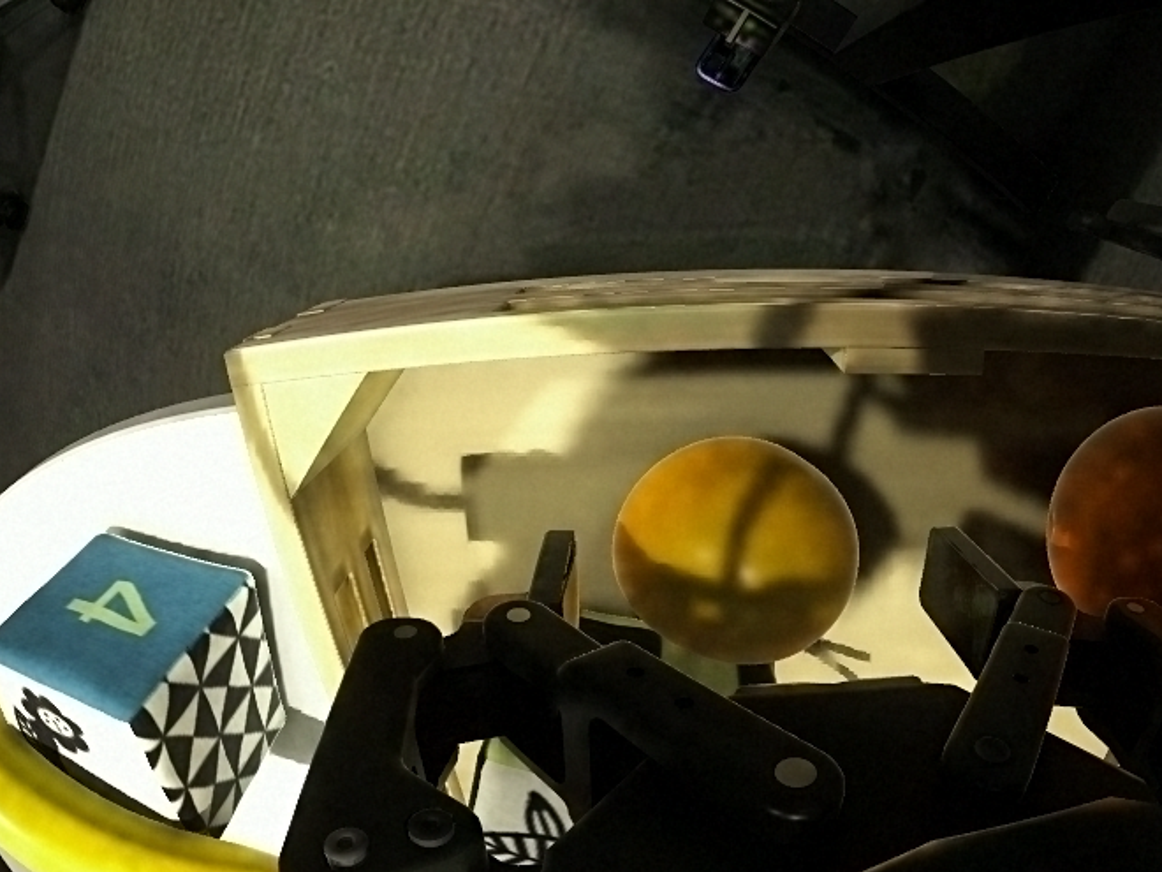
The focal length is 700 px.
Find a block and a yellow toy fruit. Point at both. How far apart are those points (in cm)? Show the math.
Block: pixel (154, 663), depth ≈ 16.8 cm
Yellow toy fruit: pixel (701, 543), depth ≈ 15.0 cm
Offset in the image plane ≈ 16.1 cm
Depth offset = 16.8 - 15.0 = 1.8 cm
Straight-line distance = √(offset in the image plane² + depth offset²) = √(16.1² + 1.8²) = 16.2 cm
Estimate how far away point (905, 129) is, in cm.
76.6
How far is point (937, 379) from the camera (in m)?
0.181
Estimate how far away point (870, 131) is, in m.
0.772
